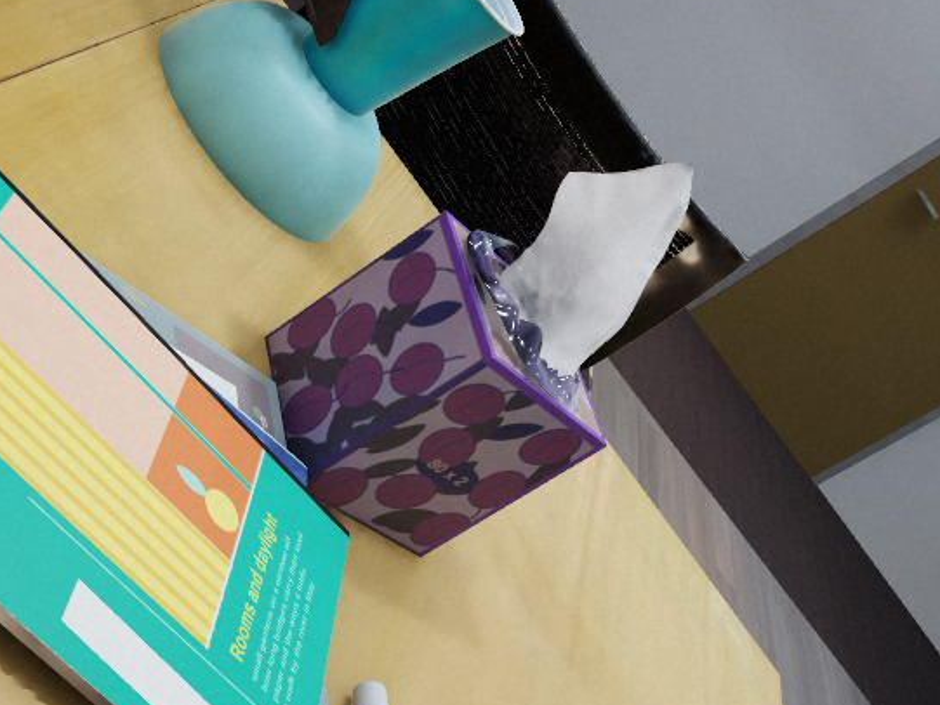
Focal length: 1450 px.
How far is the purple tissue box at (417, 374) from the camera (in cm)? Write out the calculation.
Physical span ≈ 15.2 cm
Opposite edges: (356, 272), (498, 510)
Span in pixels = √((498 - 356)² + (510 - 272)²) = 277 px
Depth = focal length · physical span / span in pixels = 1450 · 15.2 / 277 = 79.6 cm
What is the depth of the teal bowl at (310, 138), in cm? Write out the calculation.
Physical span ≈ 15.8 cm
Opposite edges: (201, 10), (350, 216)
Span in pixels = √((350 - 201)² + (216 - 10)²) = 254 px
Depth = focal length · physical span / span in pixels = 1450 · 15.8 / 254 = 90.2 cm
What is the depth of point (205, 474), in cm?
64.6
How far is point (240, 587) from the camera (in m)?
0.624
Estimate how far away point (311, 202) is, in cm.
91.1
